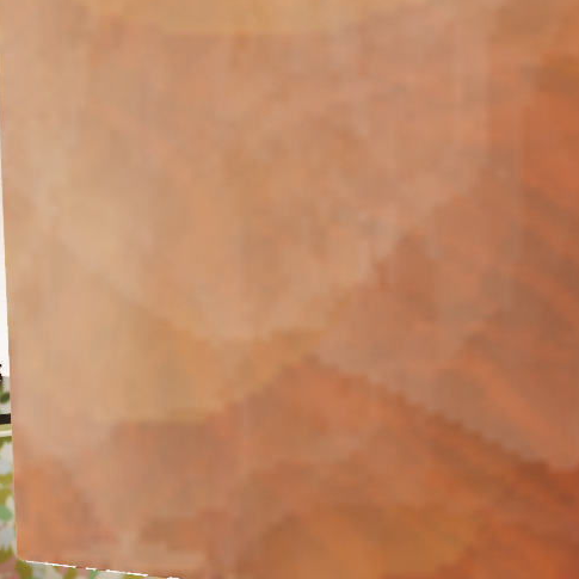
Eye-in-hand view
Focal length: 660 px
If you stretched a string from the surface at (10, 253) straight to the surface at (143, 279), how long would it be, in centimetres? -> Approximately 1.7 cm.
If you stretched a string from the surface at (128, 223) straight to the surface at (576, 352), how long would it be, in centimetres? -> Approximately 2.9 cm.
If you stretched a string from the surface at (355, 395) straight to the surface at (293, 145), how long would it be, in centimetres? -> Approximately 1.3 cm.
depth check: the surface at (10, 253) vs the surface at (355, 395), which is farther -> The surface at (10, 253).
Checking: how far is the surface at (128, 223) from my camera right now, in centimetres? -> Approximately 4.3 cm.
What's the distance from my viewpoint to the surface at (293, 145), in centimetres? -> Approximately 3.5 cm.
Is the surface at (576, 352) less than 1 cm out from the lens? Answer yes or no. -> No.
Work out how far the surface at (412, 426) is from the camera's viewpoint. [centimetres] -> Approximately 2.8 cm.
